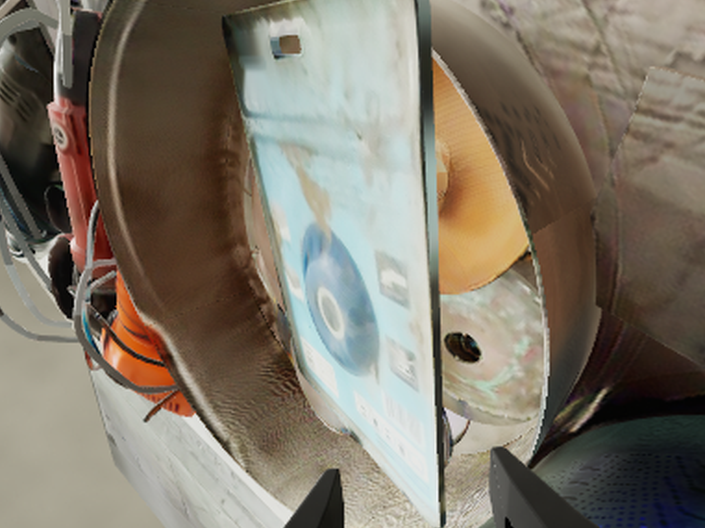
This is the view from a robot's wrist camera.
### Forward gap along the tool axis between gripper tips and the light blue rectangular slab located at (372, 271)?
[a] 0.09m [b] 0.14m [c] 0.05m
a

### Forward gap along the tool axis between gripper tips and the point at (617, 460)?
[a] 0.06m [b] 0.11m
a

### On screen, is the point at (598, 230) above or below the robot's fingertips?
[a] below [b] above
b

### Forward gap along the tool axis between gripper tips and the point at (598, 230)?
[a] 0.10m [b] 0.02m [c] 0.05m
a

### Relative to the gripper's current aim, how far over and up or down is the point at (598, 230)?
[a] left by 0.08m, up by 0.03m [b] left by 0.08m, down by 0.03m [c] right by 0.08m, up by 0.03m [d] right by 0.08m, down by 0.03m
c

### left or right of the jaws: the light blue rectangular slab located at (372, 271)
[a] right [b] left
b

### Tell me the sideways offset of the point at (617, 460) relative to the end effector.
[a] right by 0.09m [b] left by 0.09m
a

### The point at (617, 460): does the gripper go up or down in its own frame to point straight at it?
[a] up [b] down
b

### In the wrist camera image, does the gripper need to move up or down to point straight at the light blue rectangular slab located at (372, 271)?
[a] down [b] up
b

